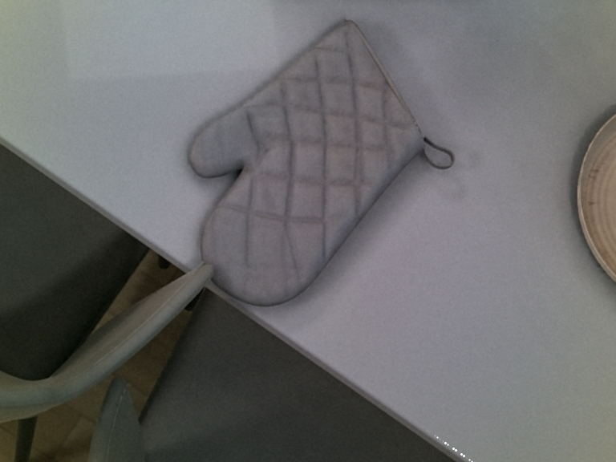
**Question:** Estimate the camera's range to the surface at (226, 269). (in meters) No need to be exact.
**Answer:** 1.7

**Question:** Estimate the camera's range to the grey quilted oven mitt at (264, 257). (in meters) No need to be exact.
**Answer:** 1.7

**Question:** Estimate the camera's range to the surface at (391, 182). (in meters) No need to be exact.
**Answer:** 1.8

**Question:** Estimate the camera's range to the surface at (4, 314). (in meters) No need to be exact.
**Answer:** 2.0

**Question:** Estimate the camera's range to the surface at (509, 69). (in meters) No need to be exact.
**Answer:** 1.9

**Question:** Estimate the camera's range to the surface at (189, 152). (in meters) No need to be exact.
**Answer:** 1.7

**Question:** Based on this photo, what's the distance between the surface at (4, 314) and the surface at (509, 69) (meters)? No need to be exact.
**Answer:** 0.6

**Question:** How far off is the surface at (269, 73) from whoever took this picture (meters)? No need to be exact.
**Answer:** 1.8

